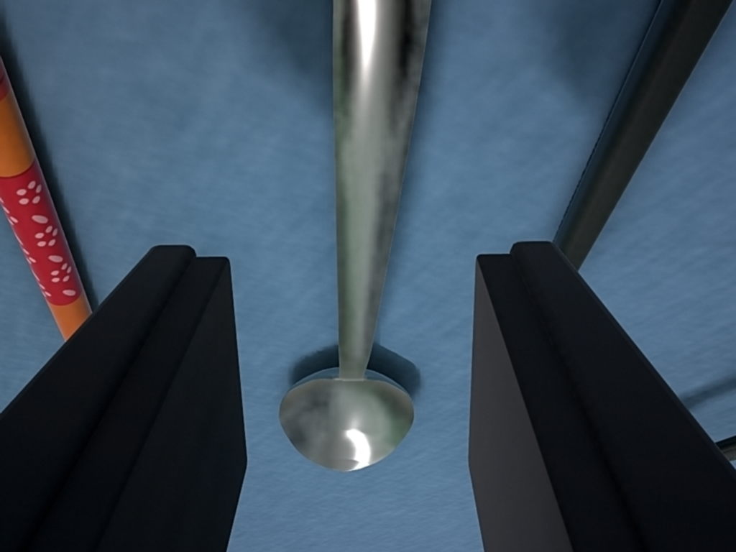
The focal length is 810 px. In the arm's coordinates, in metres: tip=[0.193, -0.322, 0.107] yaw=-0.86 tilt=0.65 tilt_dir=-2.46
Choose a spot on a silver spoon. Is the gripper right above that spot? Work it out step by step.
Silver spoon: at (375, 106)
Where the gripper would land: (359, 196)
Offset right in the image ≈ 0.003 m
Offset up in the image ≈ 0.012 m
Image right, in the arm's axes = (cos(yaw), sin(yaw)) = (cos(-0.86), sin(-0.86)) = (0.652, -0.758)
Image up, in the arm's axes = (-sin(yaw), cos(yaw)) = (0.758, 0.652)
Move = offset right × image right + offset up × image up = 0.003 × (0.652, -0.758) + 0.012 × (0.758, 0.652) = (0.011, 0.006) m
New position = tip + move = (0.193, -0.322) + (0.011, 0.006) = (0.204, -0.316) m
Distance to move = √(0.011² + 0.006²) = 0.013 m
Lined up (within 0.02 m)? 0.013 < 0.02, so yes
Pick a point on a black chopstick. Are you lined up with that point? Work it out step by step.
Black chopstick: at (667, 70)
Where the gripper would land: (359, 196)
Offset right in the image ≈ 0.031 m
Offset up in the image ≈ 0.010 m
Image right, in the arm's axes = (cos(yaw), sin(yaw)) = (cos(-0.86), sin(-0.86)) = (0.652, -0.758)
Image up, in the arm's axes = (-sin(yaw), cos(yaw)) = (0.758, 0.652)
Move = offset right × image right + offset up × image up = 0.031 × (0.652, -0.758) + 0.010 × (0.758, 0.652) = (0.028, -0.017) m
New position = tip + move = (0.193, -0.322) + (0.028, -0.017) = (0.221, -0.339) m
Distance to move = √(0.028² + (-0.017)²) = 0.033 m
Lined up (within 0.02 m)? 0.033 ≥ 0.02, so no
